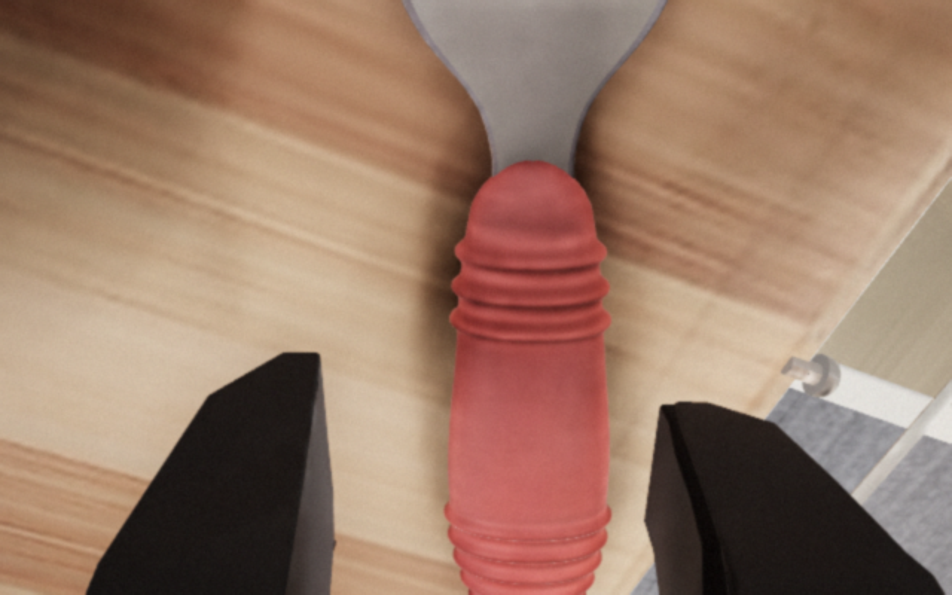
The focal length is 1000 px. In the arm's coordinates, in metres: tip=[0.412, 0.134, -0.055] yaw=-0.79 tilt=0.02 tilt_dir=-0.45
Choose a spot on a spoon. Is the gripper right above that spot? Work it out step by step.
Spoon: at (567, 51)
Spot straight below the gripper: (490, 397)
Offset right in the image ≈ 0.009 m
Offset up in the image ≈ 0.039 m
Image right, in the arm's axes = (cos(yaw), sin(yaw)) = (cos(-0.79), sin(-0.79)) = (0.704, -0.710)
Image up, in the arm's axes = (-sin(yaw), cos(yaw)) = (0.710, 0.704)
Move = offset right · image right + offset up · image up = 0.009 · (0.704, -0.710) + 0.039 · (0.710, 0.704) = (0.034, 0.021) m
Target = tip + move = (0.412, 0.134) + (0.034, 0.021) = (0.446, 0.155) m
Distance to move = √(0.034² + 0.021²) = 0.040 m
Lined up (within 0.02 m)? 0.040 ≥ 0.02, so no
